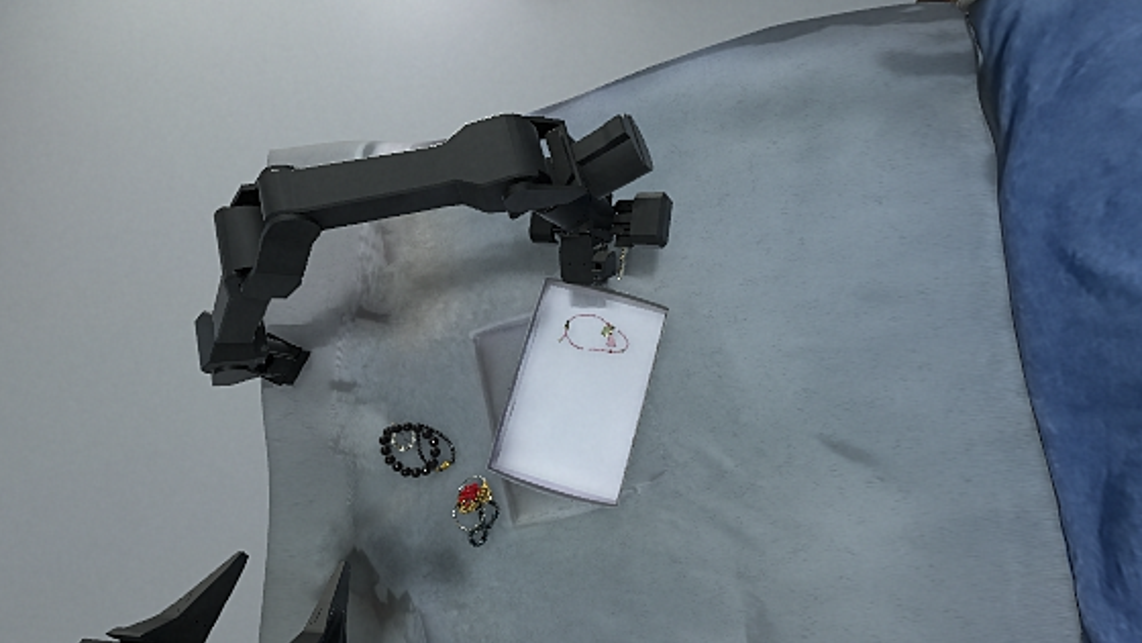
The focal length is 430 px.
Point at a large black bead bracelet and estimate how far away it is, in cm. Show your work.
Location: (427, 468)
Edges: (379, 450), (439, 450)
Size in pixels = 439 − 379 = 60 px
Actual size ≈ 9.3 cm
Distance = focal length × actual size ÷ size in pixels = 430 × 9.3 ÷ 60 = 66.7 cm
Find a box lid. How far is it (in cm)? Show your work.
Location: (584, 446)
Edges: (549, 495), (608, 287)
Size in pixels = √((608 − 549)² + (495 − 287)²) = 216 px
Actual size ≈ 32.4 cm
Distance = focal length × actual size ÷ size in pixels = 430 × 32.4 ÷ 216 = 64.5 cm
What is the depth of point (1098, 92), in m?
0.578
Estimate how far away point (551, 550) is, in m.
0.640
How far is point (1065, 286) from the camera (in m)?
0.623
